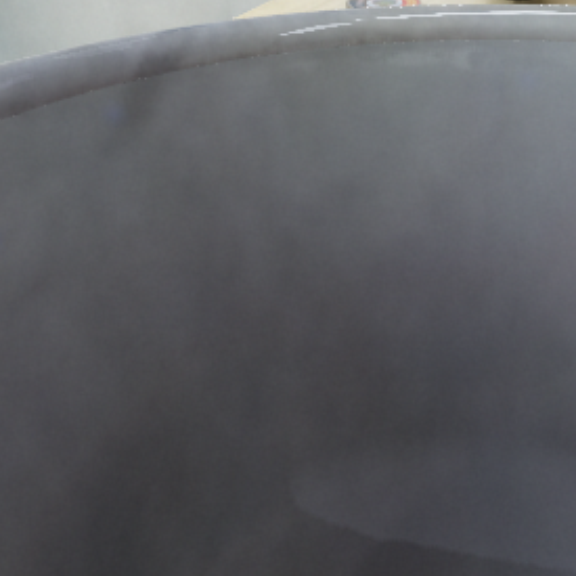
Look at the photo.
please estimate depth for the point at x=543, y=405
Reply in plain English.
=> 3 inches, roughly.
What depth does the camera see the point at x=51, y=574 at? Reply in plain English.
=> 2 inches, roughly.
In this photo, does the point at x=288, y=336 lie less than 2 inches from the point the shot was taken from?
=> No
